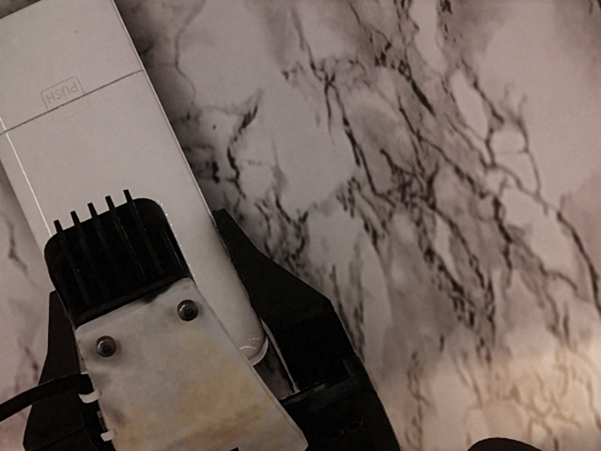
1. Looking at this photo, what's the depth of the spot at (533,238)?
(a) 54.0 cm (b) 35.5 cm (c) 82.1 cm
c
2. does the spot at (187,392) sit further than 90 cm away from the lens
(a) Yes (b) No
b
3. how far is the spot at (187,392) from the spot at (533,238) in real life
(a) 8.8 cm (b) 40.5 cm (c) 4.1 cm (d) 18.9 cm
d
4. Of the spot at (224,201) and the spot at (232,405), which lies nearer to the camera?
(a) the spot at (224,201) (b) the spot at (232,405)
b
